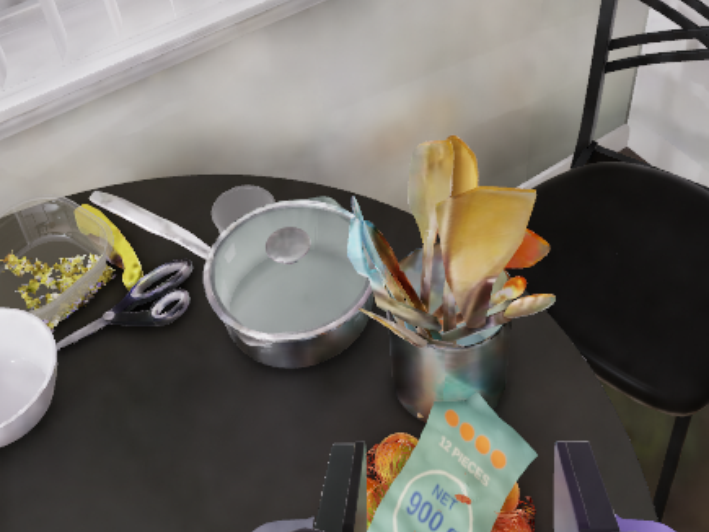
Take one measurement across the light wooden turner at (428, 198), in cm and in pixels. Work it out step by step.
Real size ≈ 17.1 cm
Opposite edges: (422, 300), (433, 140)
Size in the image = √((433 − 422)² + (300 − 140)²) = 160 px
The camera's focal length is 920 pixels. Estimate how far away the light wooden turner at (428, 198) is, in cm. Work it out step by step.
Depth = focal length × real size ÷ size in the image = 920 × 17.1 ÷ 160 = 98.3 cm
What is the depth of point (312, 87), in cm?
154.0
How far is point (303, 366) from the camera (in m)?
1.050
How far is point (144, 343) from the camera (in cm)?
108.7
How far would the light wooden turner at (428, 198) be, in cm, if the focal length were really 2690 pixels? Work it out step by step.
Depth = focal length × real size ÷ size in the image = 2690 × 17.1 ÷ 160 = 287.5 cm
